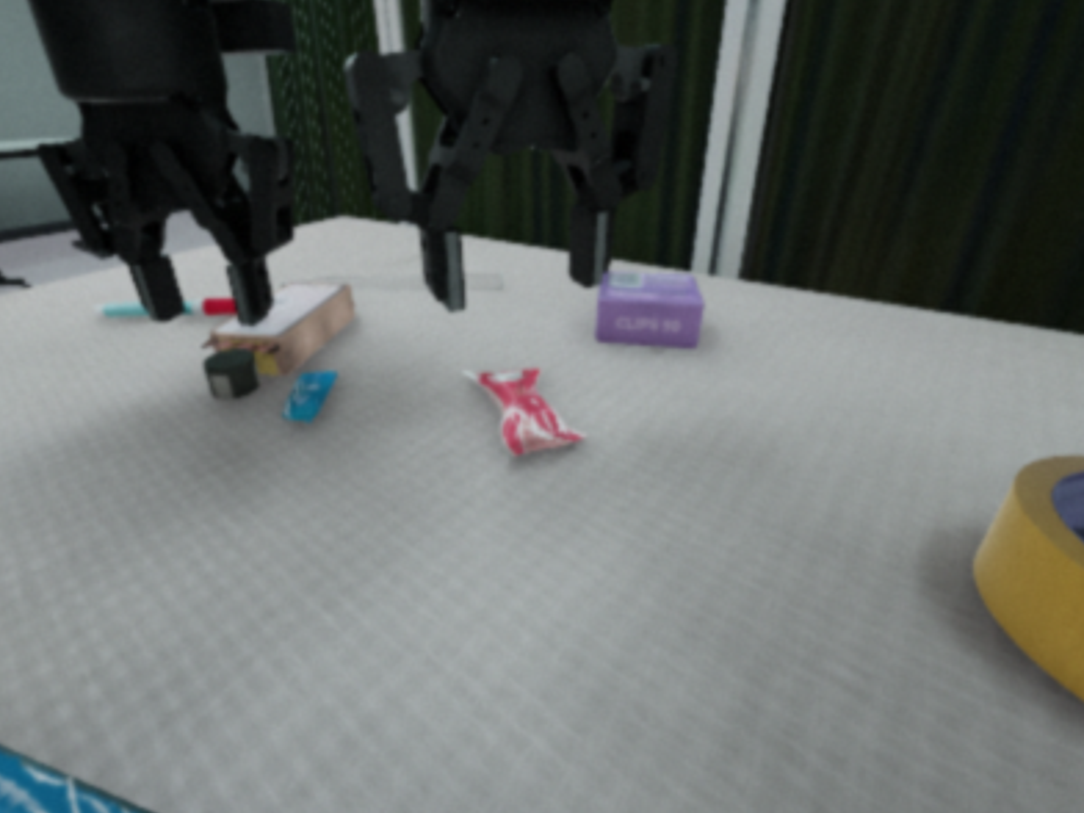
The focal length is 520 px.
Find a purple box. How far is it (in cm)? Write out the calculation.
Pixel: (673, 305)
Edges: (597, 307), (701, 312)
Size in pixels = sqrt((701 - 597)**2 + (312 - 307)**2) = 104 px
True size ~ 7.1 cm
Depth = focal length * true size / size in pixels = 520 * 7.1 / 104 = 35.5 cm
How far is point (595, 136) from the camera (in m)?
0.215
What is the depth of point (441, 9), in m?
0.183
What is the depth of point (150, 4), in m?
0.226
